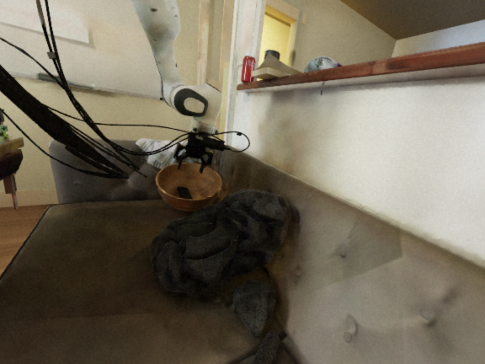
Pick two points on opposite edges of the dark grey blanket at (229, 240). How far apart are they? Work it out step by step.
Actual span ≈ 35.4 cm
Opposite edges: (155, 273), (289, 214)
Apparent span = √((289 − 155)² + (273 − 214)²) = 146 px
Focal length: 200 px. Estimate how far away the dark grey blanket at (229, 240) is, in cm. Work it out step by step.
Depth = focal length × actual span / apparent span = 200 × 35.4 / 146 = 48.5 cm
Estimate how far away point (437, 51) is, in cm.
37.0
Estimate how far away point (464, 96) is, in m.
0.40
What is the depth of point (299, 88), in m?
0.76
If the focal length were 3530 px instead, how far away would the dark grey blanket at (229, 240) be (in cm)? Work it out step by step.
Depth = focal length × actual span / apparent span = 3530 × 35.4 / 146 = 855.9 cm
